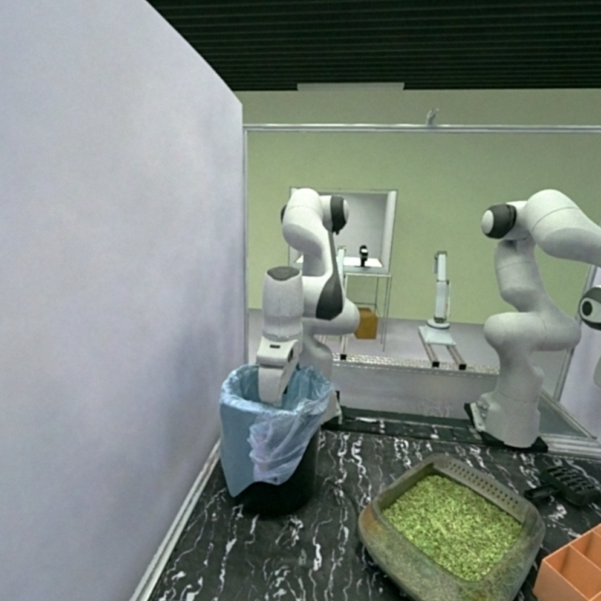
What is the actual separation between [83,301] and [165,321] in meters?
0.234

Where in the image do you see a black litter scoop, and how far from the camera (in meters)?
[578,500], 0.787 meters

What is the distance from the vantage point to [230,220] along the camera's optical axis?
1.073 m

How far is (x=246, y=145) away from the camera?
117.1 centimetres

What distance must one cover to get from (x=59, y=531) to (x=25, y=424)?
7.15 inches

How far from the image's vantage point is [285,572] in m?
0.630

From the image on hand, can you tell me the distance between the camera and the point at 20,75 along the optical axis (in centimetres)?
37.5

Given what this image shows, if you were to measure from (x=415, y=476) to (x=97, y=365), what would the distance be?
2.454 ft

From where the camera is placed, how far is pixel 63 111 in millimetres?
433

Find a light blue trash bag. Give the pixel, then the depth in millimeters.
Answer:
(263, 451), 678 millimeters

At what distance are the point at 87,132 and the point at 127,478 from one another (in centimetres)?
58.1

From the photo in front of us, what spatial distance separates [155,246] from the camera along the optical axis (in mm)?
654

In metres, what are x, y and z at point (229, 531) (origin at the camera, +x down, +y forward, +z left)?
(0.492, 0.707, 0.152)

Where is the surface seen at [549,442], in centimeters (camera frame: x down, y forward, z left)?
(44.0, 103.3, -77.3)

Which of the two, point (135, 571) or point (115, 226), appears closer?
point (115, 226)

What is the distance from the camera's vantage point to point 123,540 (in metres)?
0.611

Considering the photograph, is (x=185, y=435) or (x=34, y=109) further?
(x=185, y=435)

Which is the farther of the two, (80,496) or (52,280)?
(80,496)

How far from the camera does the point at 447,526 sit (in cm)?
71.9
